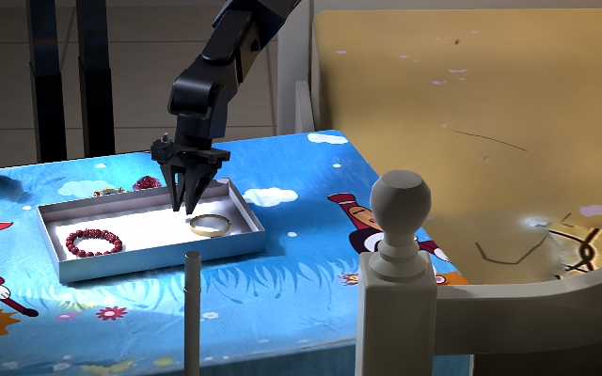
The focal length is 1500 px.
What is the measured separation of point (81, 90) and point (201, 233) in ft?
2.628

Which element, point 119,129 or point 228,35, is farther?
point 119,129

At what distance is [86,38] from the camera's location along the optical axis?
9.179 ft

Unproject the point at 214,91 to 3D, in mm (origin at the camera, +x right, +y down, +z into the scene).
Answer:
(-125, -140, 2181)

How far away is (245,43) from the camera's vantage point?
7.475 feet

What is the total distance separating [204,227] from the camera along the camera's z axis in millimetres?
2231

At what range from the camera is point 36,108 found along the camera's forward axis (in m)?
2.849

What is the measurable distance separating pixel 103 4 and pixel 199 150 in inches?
27.00

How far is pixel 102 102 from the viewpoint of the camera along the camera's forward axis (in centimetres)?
286.5

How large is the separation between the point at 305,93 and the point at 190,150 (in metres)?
1.393

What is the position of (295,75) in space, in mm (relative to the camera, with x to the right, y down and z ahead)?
(-12, -271, 3609)

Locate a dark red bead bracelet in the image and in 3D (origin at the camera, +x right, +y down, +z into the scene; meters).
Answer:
[86, 233], at (-0.315, 0.067, 2.191)

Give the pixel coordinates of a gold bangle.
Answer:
(211, 233)

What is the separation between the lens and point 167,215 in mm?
2260

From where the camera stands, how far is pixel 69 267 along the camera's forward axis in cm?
208.1

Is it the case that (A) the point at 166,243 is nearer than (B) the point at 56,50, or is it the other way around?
(A) the point at 166,243

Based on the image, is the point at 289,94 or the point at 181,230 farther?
the point at 289,94

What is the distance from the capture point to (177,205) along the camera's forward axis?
224.0 cm

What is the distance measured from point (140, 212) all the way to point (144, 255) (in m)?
0.166
